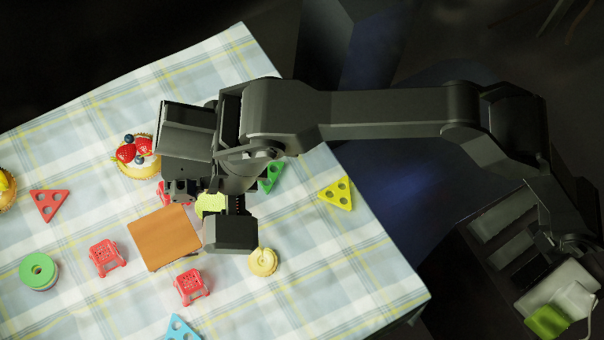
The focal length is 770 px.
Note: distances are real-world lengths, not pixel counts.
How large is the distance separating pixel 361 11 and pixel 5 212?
1.976 feet

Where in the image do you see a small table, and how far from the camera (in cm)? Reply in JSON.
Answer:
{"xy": [179, 240], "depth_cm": 97.1}

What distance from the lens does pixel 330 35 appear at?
1.304 m

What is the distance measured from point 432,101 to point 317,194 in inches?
15.35

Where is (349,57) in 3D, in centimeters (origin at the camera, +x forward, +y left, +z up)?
(129.9, -8.0, 18.9)

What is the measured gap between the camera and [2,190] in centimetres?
100.6

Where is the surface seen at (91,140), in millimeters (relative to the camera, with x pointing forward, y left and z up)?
(1088, 298, 42)

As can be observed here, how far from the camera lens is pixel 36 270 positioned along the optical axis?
3.292 feet

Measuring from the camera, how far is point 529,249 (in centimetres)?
132.6

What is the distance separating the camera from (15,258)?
1.020 meters

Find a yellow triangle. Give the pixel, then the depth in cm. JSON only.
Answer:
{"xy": [340, 194], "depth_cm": 107.8}

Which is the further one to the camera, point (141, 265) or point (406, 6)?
point (406, 6)

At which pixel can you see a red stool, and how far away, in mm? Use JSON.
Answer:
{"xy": [185, 295], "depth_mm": 979}

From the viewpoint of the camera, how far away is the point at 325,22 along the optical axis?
1295 millimetres

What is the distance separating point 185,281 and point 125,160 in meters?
0.179

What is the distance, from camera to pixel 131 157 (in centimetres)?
101.5

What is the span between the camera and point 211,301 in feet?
3.340

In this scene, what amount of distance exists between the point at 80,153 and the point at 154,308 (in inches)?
9.69

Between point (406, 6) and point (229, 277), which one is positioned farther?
point (406, 6)

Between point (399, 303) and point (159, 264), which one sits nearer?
point (159, 264)
